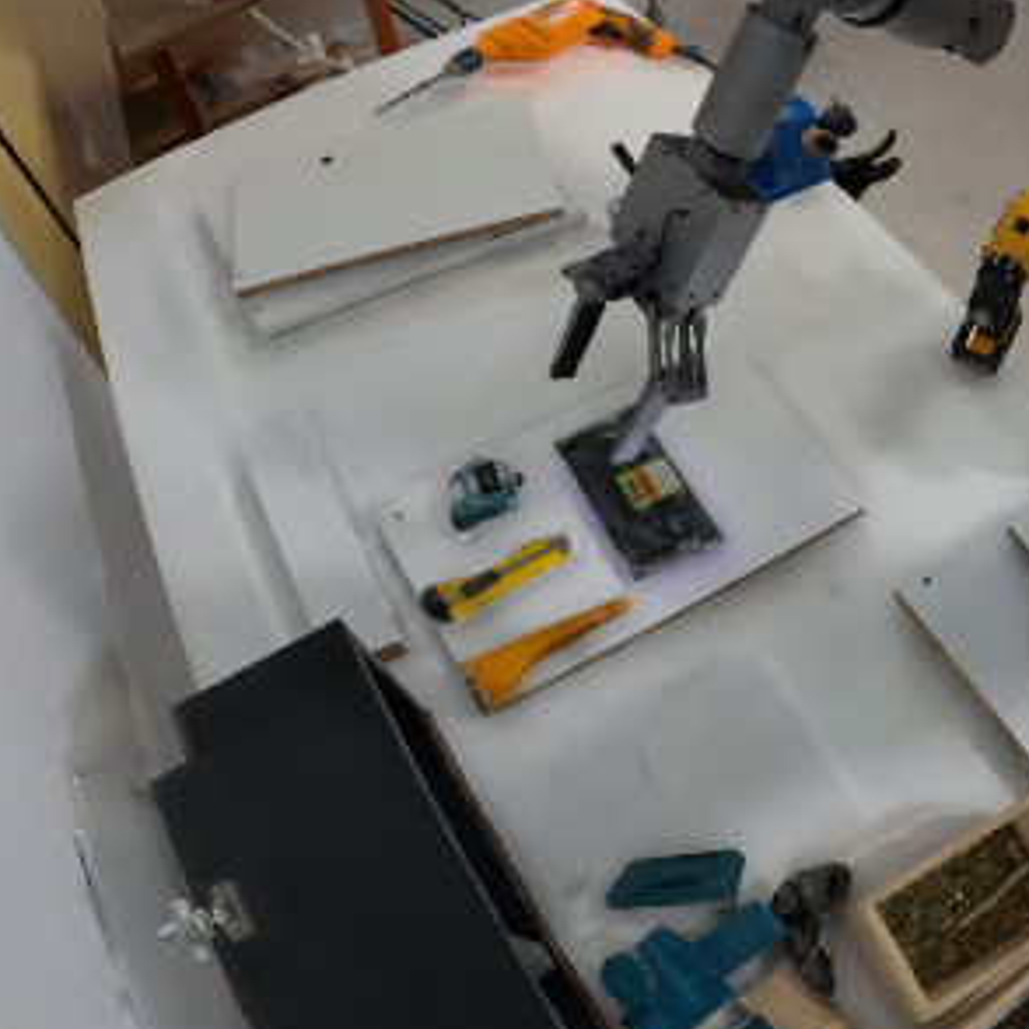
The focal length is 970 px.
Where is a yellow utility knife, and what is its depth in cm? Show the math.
Position in the image: (449, 596)
Edges: (423, 612), (580, 545)
Span in pixels = √((580 − 423)² + (612 − 545)²) = 171 px
Real span ≈ 14.8 cm
Depth = focal length × real span ÷ span in pixels = 970 × 14.8 ÷ 171 = 84.0 cm
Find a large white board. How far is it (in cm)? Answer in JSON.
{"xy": [995, 610], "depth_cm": 76.5}
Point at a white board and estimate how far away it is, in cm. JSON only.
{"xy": [726, 432], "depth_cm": 90.6}
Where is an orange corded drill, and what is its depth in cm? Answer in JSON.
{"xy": [554, 19], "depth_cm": 125.7}
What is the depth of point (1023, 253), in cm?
79.9
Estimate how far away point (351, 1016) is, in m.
0.484
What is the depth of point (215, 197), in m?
1.155
